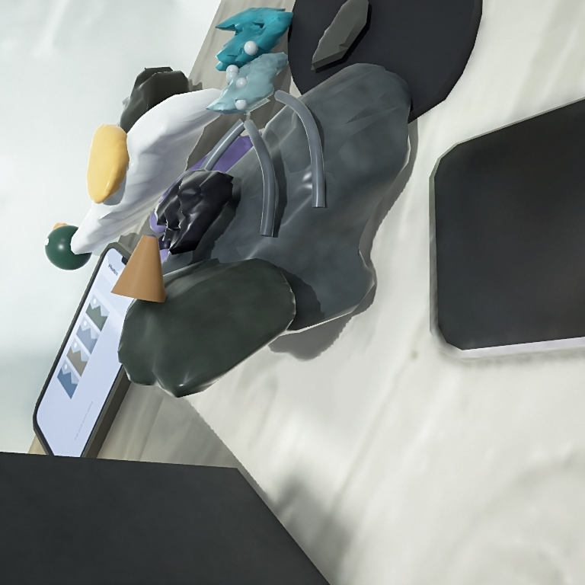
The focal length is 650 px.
The real-world distance between the white toy duck located at [145, 168] and the teal toy located at [247, 62] is approximately eight centimetres.
The z-distance from the camera to the white toy duck located at [145, 168] is thirty-three centimetres.
From the camera's viewpoint, the closer of the teal toy located at [247, 62] and the point at [250, 560] is the point at [250, 560].
Taking depth into account, the point at [244, 18] and the point at [145, 285] are twenty centimetres apart.
Seen from the camera, the point at [145, 285] lies at a depth of twenty-one centimetres.
The 3D distance between the point at [202, 355] and the point at [97, 565] comes to seven centimetres.
In camera coordinates, the point at [244, 18] has a depth of thirty-four centimetres.
Seen from the camera, the point at [97, 565] lies at a depth of twenty centimetres.
